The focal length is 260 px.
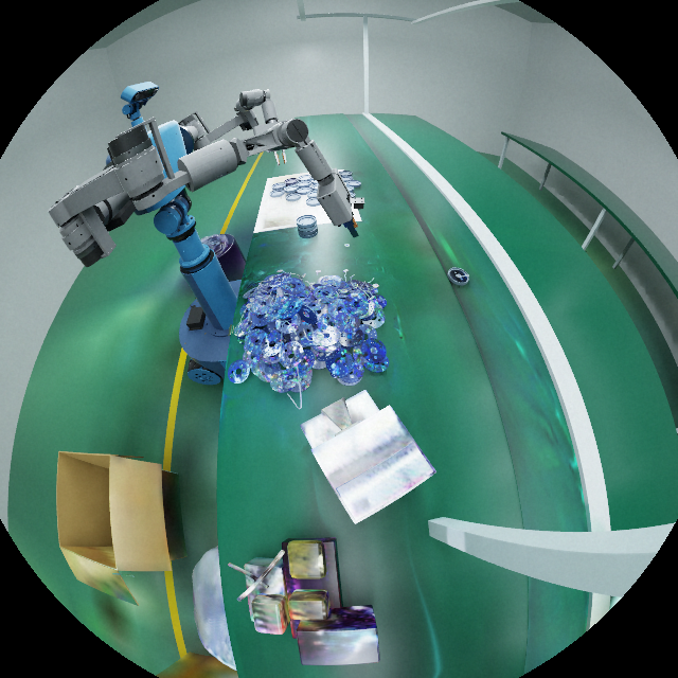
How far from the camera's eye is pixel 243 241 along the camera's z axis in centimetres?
205.5

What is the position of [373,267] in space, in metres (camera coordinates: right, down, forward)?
(0.095, -0.197, 0.706)

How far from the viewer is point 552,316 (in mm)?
598

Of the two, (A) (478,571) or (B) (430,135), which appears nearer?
(A) (478,571)

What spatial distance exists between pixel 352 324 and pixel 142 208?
0.458 metres

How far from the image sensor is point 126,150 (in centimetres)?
22.5

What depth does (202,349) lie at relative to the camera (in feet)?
3.758

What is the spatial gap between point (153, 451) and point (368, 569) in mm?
1361

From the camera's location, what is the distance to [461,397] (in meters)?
0.494

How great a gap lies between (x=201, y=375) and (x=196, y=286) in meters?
0.500

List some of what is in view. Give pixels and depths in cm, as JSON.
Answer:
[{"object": "pale grey rail", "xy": [517, 543], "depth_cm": 13.4}, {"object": "silver-white block", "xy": [379, 464], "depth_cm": 30.4}, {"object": "white rectangular sheet", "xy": [285, 212], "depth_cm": 89.6}]

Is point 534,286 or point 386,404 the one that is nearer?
point 386,404

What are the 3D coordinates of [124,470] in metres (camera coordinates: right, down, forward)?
(-0.795, 0.489, 0.664)

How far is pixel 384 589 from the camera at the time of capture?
0.303 meters

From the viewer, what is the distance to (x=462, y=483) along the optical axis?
40.1 centimetres

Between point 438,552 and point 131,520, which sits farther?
point 131,520

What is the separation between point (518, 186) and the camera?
1104mm

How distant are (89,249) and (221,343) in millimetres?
825
